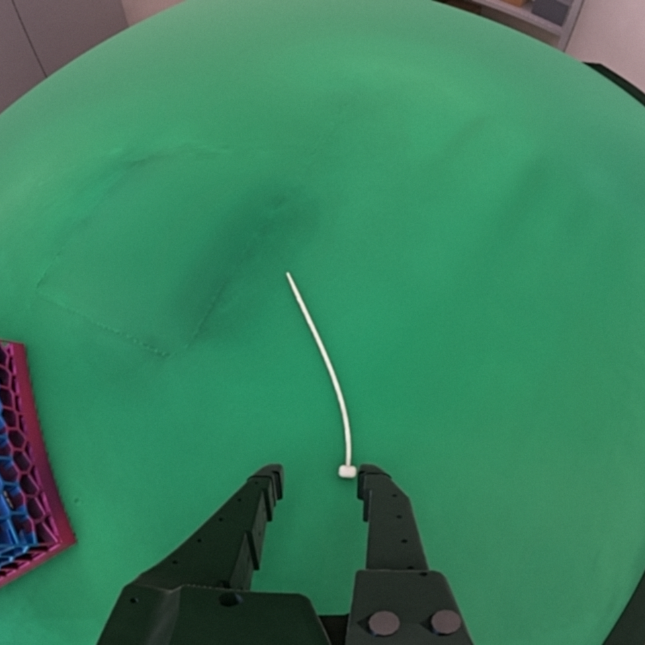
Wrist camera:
the surface at x=456, y=154 left or right of hand	Right
fingertip offset to the surface at x=212, y=213	7.7 centimeters to the left, 9.1 centimeters up, 15.3 centimeters forward
EE-frame vertical error the surface at x=637, y=195	13.4 centimeters up
lateral correction for the surface at x=637, y=195	Right
Up/down (gripper camera) from the gripper axis to the surface at x=456, y=154	Up
tool tip to the surface at x=637, y=195 along axis	19.1 centimeters
